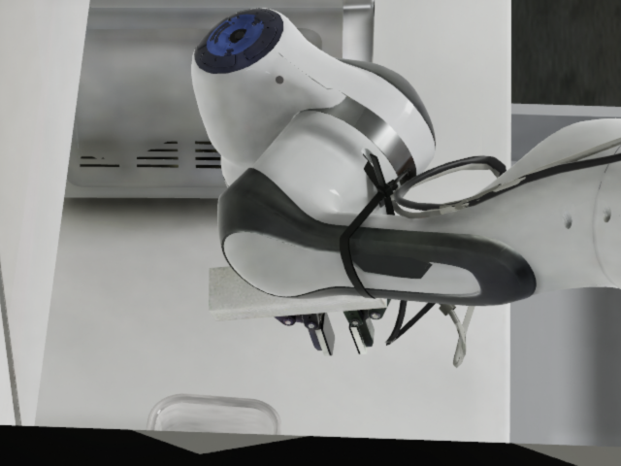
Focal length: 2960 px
**Which of the spot at pixel (264, 112) and the spot at pixel (583, 78) is at the front, depth-wise?**
the spot at pixel (264, 112)

**Which object lies further away from the lens, the spot at pixel (547, 337) or the spot at pixel (39, 52)?**
the spot at pixel (547, 337)

**i need the depth for the spot at pixel (114, 85)**
about 2.47 metres

**Please determine how far apart the spot at pixel (39, 52) and the spot at pixel (264, 112) are.**
about 0.51 metres

**If I'm looking through this camera, how far away is the spot at pixel (277, 309)?**
about 2.18 metres

**Tell me the distance from the camera to the spot at pixel (382, 288).**
about 2.02 metres

